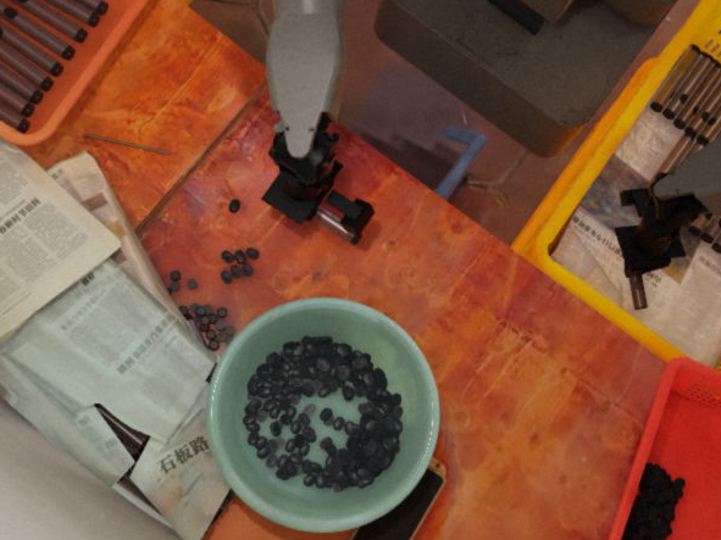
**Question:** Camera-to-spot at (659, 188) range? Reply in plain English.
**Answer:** The camera depth at the spot at (659, 188) is 156 centimetres.

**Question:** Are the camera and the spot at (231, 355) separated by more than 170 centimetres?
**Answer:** No.

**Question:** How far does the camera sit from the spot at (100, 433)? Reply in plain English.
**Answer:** The range from the camera to the spot at (100, 433) is 137 centimetres.

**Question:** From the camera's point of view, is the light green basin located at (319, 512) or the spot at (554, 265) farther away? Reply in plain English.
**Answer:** Comparing how far the spot at (554, 265) and the light green basin located at (319, 512) are from the camera, the farther is the spot at (554, 265).

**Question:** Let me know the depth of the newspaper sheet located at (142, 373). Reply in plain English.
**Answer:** The newspaper sheet located at (142, 373) sits 139 centimetres from the camera.

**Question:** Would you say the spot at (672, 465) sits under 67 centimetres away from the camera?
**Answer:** No.

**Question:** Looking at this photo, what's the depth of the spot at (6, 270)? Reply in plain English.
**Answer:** The camera sees the spot at (6, 270) at a depth of 138 centimetres.

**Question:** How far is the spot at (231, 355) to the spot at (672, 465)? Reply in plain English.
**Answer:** A straight line from the spot at (231, 355) to the spot at (672, 465) would be 66 centimetres long.

